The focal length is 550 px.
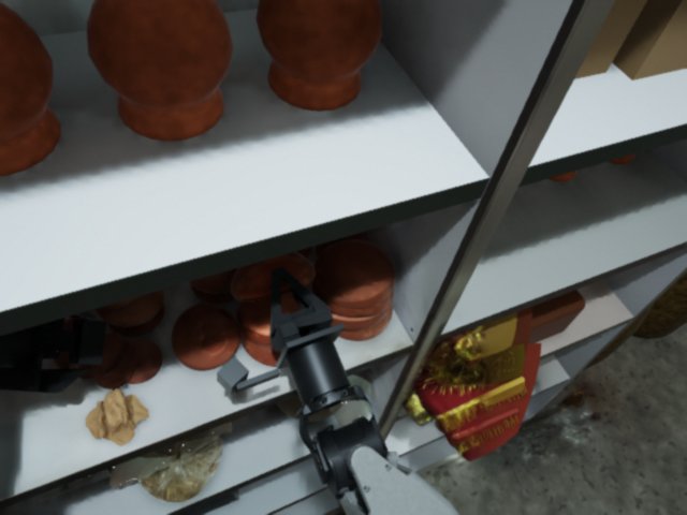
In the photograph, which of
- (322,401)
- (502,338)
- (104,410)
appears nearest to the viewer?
(322,401)

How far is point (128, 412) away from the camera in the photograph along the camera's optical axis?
66.2cm

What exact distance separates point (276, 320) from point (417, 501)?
234mm

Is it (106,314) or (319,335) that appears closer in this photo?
(319,335)

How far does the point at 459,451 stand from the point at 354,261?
400 mm

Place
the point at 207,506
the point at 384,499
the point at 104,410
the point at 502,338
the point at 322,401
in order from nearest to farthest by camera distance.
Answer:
the point at 384,499 → the point at 322,401 → the point at 104,410 → the point at 502,338 → the point at 207,506

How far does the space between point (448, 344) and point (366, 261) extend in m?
0.283

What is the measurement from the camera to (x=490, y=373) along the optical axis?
36.71 inches

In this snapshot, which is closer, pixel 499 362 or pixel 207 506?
pixel 499 362

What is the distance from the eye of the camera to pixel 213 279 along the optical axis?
719 millimetres

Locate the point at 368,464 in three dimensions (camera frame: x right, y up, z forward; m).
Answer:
(0.025, -0.204, 0.547)

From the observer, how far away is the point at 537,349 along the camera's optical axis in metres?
1.014

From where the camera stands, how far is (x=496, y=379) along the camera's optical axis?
0.940 metres

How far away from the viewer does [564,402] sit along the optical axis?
1903mm

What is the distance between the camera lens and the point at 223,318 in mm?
707

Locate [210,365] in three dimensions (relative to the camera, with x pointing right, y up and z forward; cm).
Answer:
(-16.7, -13.6, 69.9)

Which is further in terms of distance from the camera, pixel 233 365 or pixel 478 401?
pixel 478 401

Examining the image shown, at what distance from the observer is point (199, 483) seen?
90.3 cm

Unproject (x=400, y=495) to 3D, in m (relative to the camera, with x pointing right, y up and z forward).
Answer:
(0.057, -0.237, 0.552)

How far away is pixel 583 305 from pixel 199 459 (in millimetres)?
785

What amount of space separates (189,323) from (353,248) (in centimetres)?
22.9

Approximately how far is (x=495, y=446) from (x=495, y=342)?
175 millimetres

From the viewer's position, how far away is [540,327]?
1.088 meters
